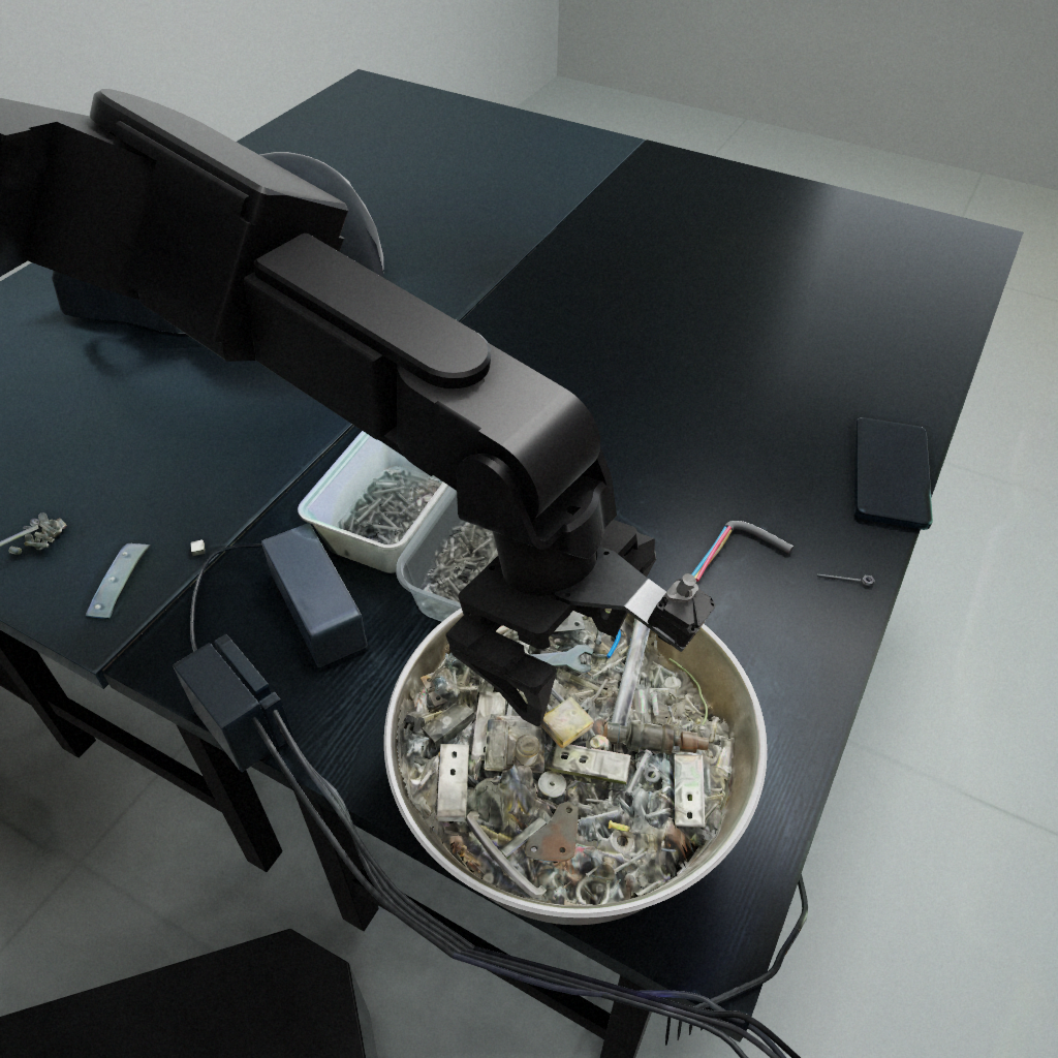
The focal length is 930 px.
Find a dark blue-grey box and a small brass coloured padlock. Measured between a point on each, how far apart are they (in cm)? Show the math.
Dark blue-grey box: pixel (321, 598), depth ≈ 82.4 cm
Small brass coloured padlock: pixel (563, 725), depth ≈ 67.4 cm
Gap in the image plane ≈ 22.4 cm
Depth gap = 82.4 − 67.4 = 15.0 cm
Straight-line distance = √(gap in the image plane² + depth gap²) = √(22.4² + 15.0²) = 27.0 cm
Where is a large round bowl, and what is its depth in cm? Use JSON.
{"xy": [741, 806], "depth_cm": 64.5}
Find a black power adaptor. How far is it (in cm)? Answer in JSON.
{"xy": [217, 680], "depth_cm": 74.1}
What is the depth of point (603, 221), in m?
1.364
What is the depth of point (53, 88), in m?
1.751
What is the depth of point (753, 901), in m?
0.697
